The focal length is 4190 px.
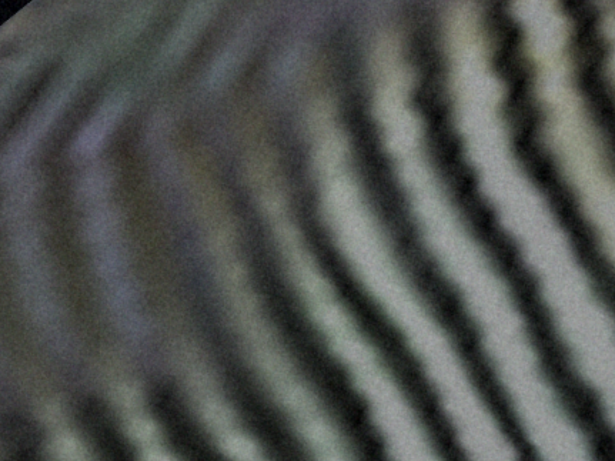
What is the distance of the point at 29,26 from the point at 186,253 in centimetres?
5.3

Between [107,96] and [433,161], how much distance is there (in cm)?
4.7

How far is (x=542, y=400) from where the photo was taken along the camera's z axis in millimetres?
574

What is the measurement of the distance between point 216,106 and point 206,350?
1.69 inches

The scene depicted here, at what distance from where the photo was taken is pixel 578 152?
1.951 ft

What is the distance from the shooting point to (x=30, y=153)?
0.58 m

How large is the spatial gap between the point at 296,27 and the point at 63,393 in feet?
0.24

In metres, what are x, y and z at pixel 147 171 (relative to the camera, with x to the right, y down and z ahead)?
(-0.022, -0.008, 0.583)

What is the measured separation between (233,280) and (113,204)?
0.066 ft

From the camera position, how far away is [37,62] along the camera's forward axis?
0.60m

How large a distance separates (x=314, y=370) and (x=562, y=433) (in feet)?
0.12

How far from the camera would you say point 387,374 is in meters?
0.57

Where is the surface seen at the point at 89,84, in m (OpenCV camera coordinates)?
(-0.031, -0.021, 0.596)

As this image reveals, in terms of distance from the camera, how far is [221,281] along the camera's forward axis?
1.879ft

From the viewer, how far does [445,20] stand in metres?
0.60

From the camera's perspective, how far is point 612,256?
1.929ft

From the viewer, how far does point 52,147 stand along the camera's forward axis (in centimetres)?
58.3

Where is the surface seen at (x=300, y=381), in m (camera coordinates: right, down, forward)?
(-0.001, 0.020, 0.565)
